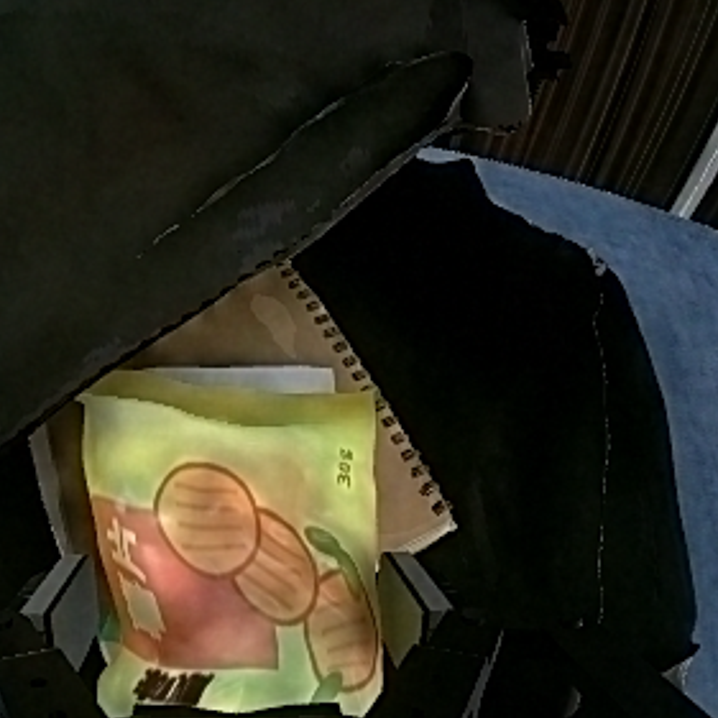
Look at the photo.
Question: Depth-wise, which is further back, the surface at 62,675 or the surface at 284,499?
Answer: It's the surface at 284,499.

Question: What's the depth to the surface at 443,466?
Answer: I'd estimate 24.5cm.

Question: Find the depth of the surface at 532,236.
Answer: It's roughly 23.9cm from the lens.

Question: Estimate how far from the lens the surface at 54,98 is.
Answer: Approximately 10.4cm.

